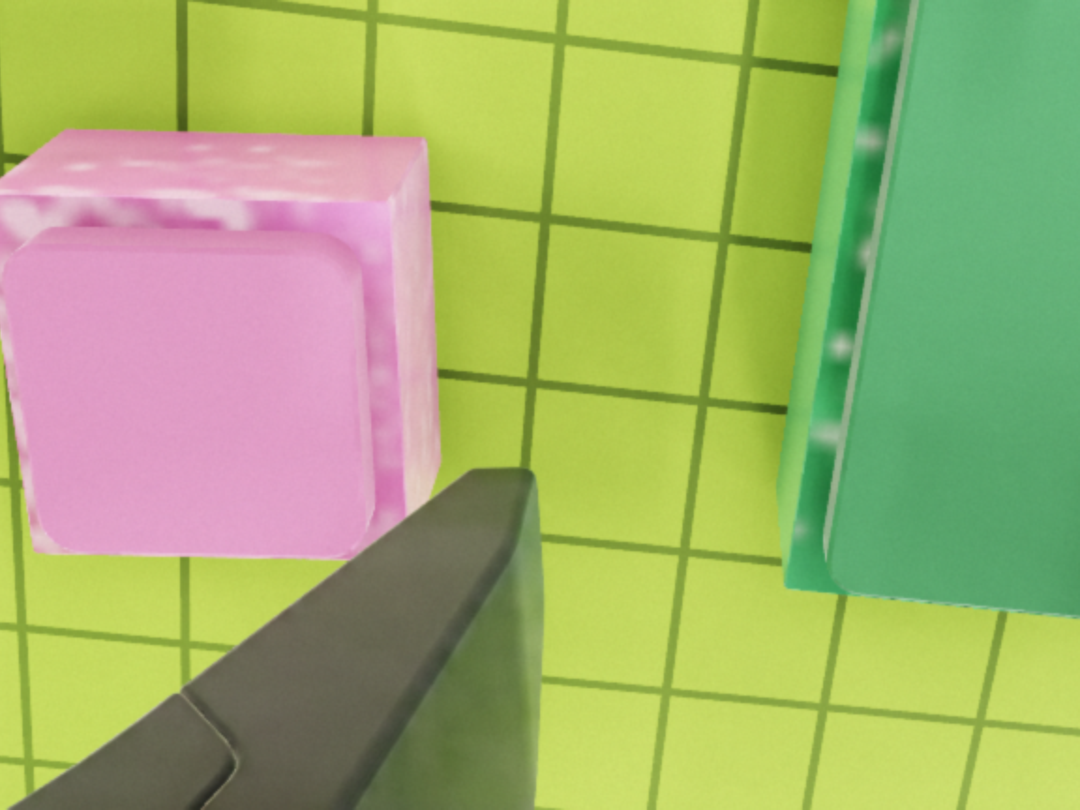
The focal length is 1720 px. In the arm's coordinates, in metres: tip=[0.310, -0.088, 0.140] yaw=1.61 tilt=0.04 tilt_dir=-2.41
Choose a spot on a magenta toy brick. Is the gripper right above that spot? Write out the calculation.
Magenta toy brick: at (139, 280)
Spot straight below the gripper: (790, 274)
Gap right in the image ~ -0.050 m
Gap up in the image ~ 0.009 m
Image right, in the arm's axes = (cos(yaw), sin(yaw)) = (cos(1.61), sin(1.61)) = (-0.039, 0.999)
Image up, in the arm's axes = (-sin(yaw), cos(yaw)) = (-0.999, -0.039)
Move = gap right * image right + gap up * image up = -0.050 * (-0.039, 0.999) + 0.009 * (-0.999, -0.039) = (-0.007, -0.050) m
Target = tip + move = (0.310, -0.088) + (-0.007, -0.050) = (0.303, -0.138) m
Length of the move = sqrt((-0.007)**2 + (-0.050)**2) = 0.050 m
Lined up (within 0.02 m)? 0.050 >= 0.02, so no
